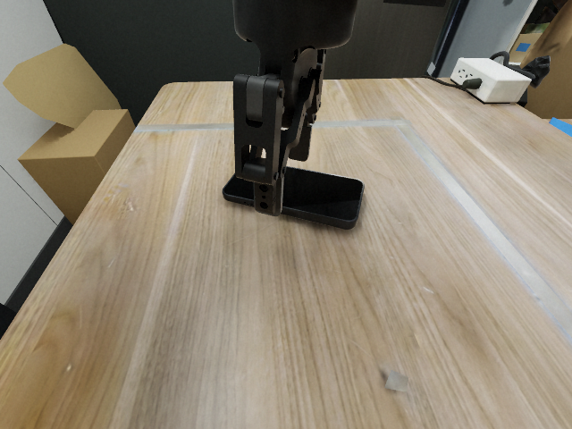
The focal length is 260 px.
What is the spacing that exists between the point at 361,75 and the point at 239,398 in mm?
1935

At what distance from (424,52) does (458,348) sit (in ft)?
6.52

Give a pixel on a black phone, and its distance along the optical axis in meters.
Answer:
[322, 195], 0.314 meters

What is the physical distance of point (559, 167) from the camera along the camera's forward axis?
38.2 centimetres

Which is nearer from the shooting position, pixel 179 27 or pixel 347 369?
pixel 347 369

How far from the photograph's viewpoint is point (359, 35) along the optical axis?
1.57 m

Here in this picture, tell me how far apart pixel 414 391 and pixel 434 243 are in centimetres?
14.9

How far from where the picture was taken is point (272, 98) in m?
0.13

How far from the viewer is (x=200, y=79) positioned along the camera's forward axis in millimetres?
1649

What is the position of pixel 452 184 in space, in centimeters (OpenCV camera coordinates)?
(22.2, -4.0, 35.3)

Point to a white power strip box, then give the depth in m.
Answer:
(509, 83), 0.503 m

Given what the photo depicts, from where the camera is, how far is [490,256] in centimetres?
27.1

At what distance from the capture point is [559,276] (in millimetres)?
256

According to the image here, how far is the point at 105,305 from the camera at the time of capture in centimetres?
23.1

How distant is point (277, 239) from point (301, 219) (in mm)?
40

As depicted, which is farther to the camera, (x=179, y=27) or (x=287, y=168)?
(x=179, y=27)

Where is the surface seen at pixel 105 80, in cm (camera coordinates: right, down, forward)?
(-109.7, -81.0, 160.4)

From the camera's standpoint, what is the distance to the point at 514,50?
132.7 cm

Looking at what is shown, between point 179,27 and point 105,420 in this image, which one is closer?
point 105,420
